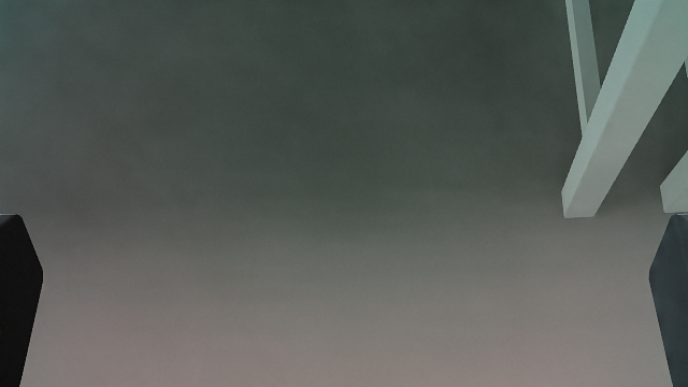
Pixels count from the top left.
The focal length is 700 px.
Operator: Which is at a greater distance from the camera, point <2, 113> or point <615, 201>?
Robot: Point <2, 113>.
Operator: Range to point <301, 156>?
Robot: 1063 millimeters.
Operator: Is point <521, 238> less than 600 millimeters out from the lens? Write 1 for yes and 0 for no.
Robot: 0
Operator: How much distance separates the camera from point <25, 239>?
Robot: 108 millimeters.
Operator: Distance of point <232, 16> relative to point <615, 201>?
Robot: 668 millimeters.
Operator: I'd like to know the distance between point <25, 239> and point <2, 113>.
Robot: 1206 millimeters.
